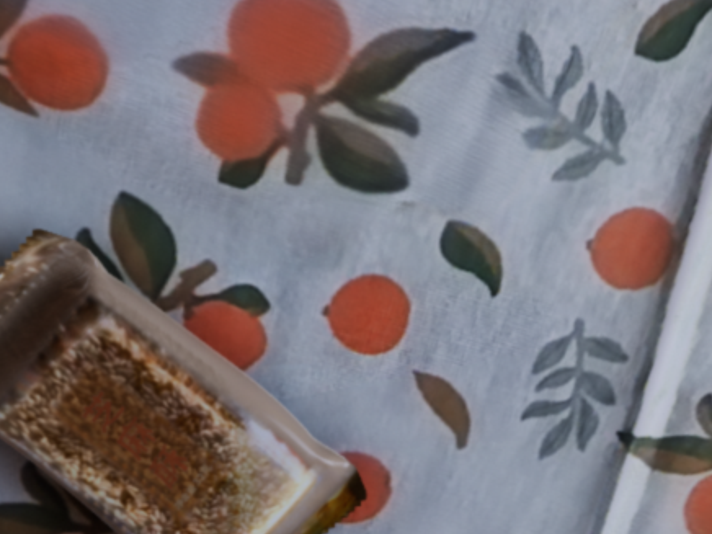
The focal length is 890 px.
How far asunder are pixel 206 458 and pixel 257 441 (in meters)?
0.013

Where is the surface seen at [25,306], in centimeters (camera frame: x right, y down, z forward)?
(-7.7, 0.9, 20.9)

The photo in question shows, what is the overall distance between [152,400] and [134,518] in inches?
1.24

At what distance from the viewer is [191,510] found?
8.56 inches

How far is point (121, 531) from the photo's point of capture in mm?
218

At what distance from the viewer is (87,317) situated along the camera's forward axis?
0.203m

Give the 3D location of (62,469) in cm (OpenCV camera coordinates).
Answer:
(-6.9, 4.8, 21.2)

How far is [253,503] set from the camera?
21.8 centimetres

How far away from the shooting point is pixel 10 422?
0.209 meters

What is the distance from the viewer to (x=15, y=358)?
20.8 cm

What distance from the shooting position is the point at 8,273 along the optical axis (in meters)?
0.203

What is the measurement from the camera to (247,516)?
219 millimetres

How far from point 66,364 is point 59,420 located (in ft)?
0.046
